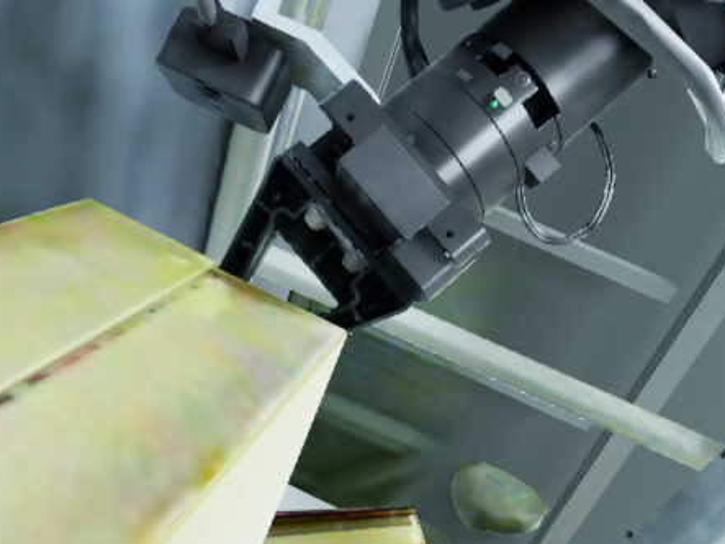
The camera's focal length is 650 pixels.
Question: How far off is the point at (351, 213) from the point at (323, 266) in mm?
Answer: About 26 mm

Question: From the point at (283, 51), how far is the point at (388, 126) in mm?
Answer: About 71 mm

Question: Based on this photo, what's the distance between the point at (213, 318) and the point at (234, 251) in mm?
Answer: About 42 mm

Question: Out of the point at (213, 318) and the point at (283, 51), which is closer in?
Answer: The point at (213, 318)

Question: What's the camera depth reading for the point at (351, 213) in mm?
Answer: About 216 mm

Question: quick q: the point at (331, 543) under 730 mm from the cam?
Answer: Yes

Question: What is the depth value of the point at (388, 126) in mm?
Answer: About 191 mm

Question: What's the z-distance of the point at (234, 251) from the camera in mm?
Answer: About 230 mm

